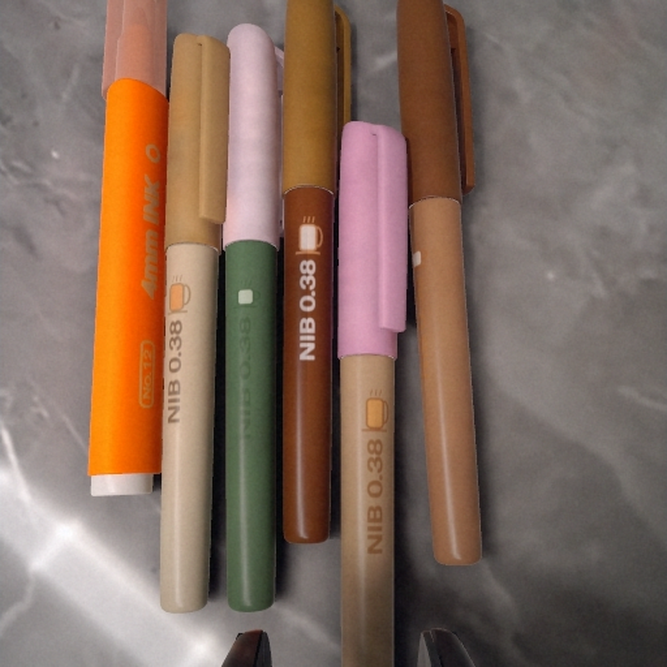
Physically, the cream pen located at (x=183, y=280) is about 79 millimeters in length.
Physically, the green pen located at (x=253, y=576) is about 79 millimeters in length.
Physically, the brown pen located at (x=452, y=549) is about 79 millimeters in length.
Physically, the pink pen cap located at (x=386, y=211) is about 53 millimeters in length.
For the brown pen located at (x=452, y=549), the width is 11 millimeters.
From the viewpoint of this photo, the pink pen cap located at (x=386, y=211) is 134 millimeters away.
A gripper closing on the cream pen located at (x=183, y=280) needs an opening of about 11 millimeters.
